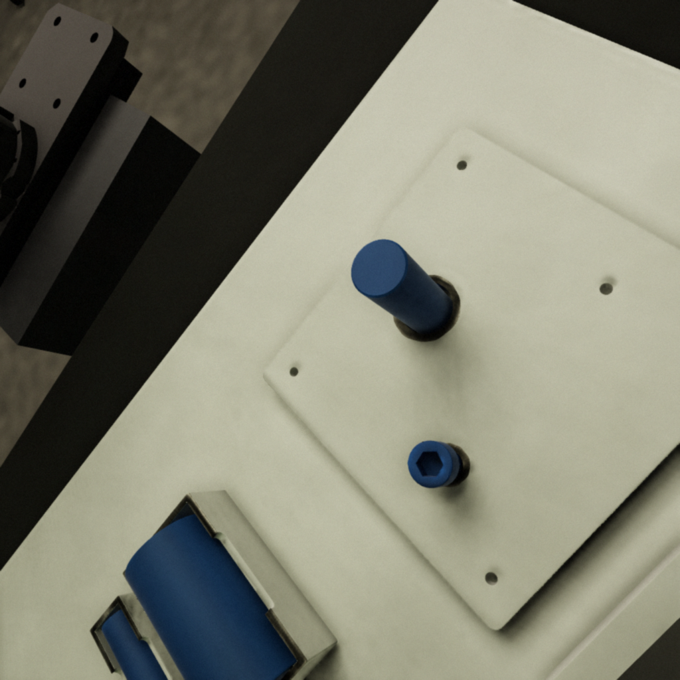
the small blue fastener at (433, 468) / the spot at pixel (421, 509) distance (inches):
0.8
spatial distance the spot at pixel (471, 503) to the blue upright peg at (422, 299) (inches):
2.4
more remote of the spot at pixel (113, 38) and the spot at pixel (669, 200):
spot at pixel (113, 38)
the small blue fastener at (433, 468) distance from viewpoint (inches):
5.9
